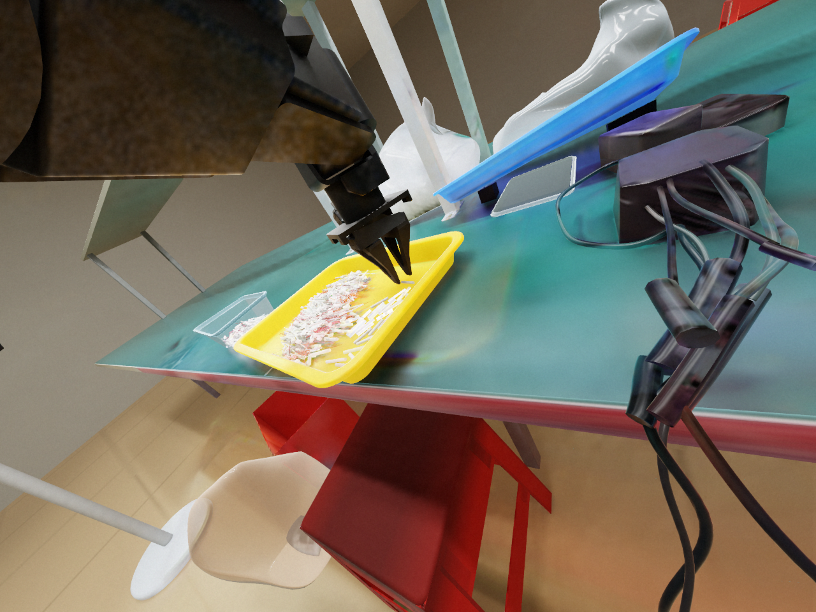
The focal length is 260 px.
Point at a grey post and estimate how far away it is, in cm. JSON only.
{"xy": [377, 22], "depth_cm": 40.1}
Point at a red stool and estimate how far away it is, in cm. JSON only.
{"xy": [391, 501], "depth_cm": 43.3}
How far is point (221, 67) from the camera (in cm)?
9.0
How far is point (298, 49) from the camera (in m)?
0.148
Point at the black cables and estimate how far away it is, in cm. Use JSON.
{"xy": [700, 357], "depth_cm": 11.3}
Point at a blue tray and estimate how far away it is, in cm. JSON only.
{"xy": [554, 132], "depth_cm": 34.1}
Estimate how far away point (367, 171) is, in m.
0.284
